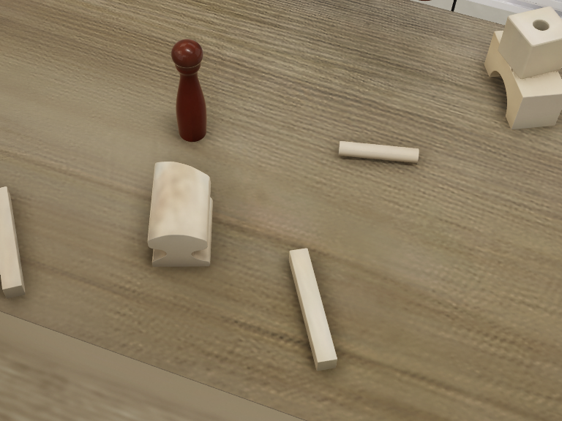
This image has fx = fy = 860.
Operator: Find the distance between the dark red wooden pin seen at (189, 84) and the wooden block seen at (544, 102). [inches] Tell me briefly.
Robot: ~8.5 inches
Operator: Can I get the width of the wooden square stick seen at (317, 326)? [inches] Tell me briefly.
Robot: The wooden square stick seen at (317, 326): about 0.5 inches.
